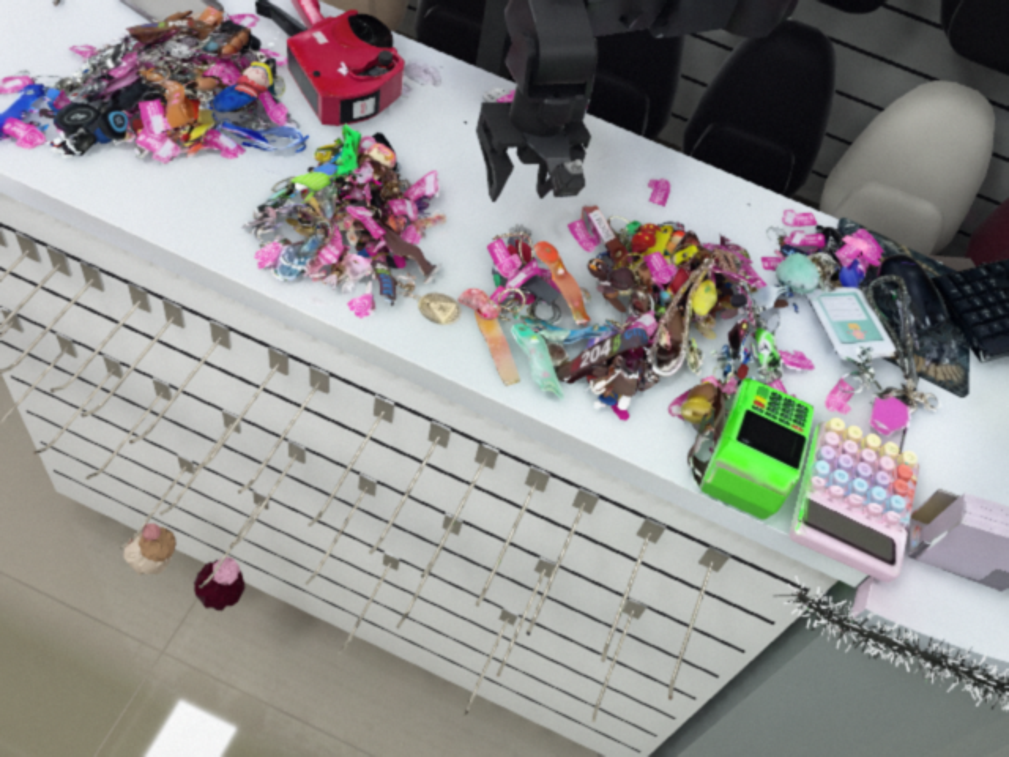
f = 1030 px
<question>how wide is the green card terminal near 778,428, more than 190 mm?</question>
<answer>no</answer>
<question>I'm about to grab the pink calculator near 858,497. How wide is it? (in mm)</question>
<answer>116 mm</answer>
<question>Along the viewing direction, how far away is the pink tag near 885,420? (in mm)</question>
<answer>1143 mm</answer>
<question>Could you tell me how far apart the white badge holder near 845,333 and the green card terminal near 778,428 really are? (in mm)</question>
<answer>185 mm</answer>
